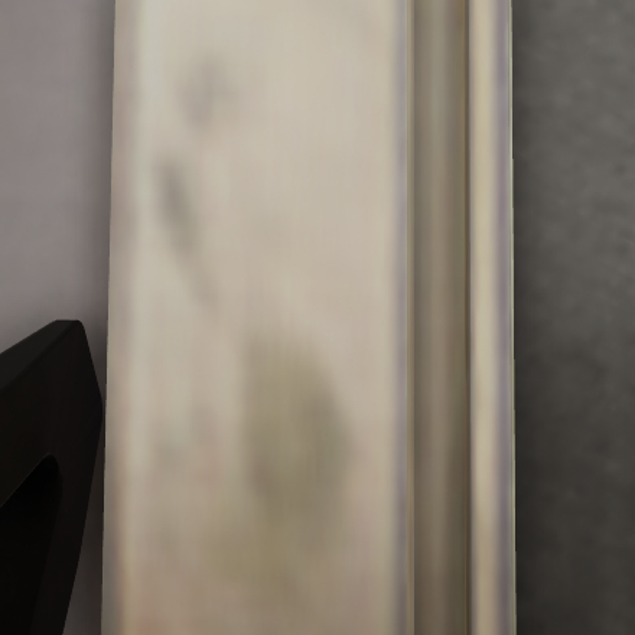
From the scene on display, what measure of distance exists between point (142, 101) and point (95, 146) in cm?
2.5

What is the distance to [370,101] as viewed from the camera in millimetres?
80

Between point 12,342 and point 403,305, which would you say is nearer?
point 403,305

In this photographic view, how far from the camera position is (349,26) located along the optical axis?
0.262 ft

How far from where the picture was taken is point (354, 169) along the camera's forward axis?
79 mm

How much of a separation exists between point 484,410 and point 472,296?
0.035 feet

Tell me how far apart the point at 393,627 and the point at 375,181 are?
0.133 ft

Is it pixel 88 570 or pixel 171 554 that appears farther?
pixel 88 570

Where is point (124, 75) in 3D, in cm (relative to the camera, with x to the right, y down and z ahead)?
(-1.8, -2.3, 8.1)

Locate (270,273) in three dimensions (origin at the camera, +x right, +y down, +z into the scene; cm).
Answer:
(-0.4, -0.4, 8.0)

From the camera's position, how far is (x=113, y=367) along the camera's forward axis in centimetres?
8.0

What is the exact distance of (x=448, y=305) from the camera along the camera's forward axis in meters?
0.09

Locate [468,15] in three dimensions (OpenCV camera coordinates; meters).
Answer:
(0.014, -0.029, 0.081)

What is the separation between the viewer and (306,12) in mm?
80

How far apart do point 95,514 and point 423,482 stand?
4.1cm

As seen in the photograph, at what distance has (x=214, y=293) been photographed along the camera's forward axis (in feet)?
0.26

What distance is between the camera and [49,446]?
0.276 ft

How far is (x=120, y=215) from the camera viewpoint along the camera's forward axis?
8.1 centimetres

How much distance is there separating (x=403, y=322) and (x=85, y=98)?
5.1 cm
